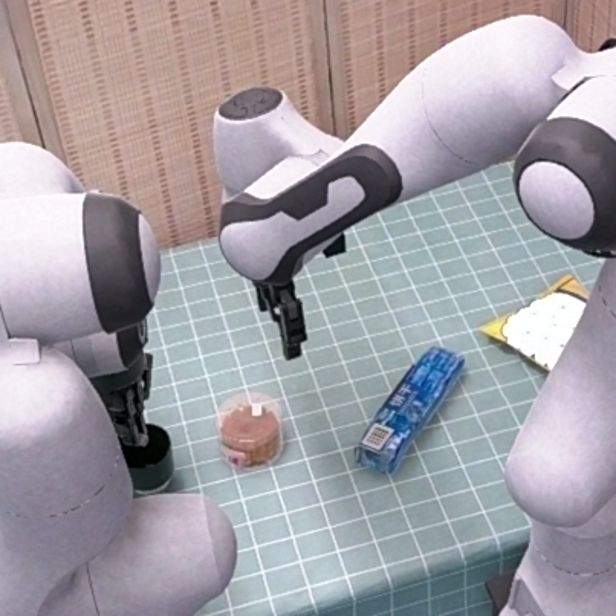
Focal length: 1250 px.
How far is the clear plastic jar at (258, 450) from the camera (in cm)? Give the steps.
True size ~ 8.0 cm
Opposite edges: (221, 456), (282, 447)
Size in pixels = sqrt((282 - 221)**2 + (456 - 447)**2) = 62 px
Distance from the camera = focal length * true size / size in pixels = 1250 * 8.0 / 62 = 161.3 cm
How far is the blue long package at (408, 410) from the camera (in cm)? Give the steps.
True size ~ 6.2 cm
Opposite edges: (388, 396), (427, 423)
Size in pixels = sqrt((427 - 388)**2 + (423 - 396)**2) = 47 px
Distance from the camera = focal length * true size / size in pixels = 1250 * 6.2 / 47 = 164.9 cm
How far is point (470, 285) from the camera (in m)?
1.863
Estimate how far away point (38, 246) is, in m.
0.875
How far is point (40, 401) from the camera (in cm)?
88.2
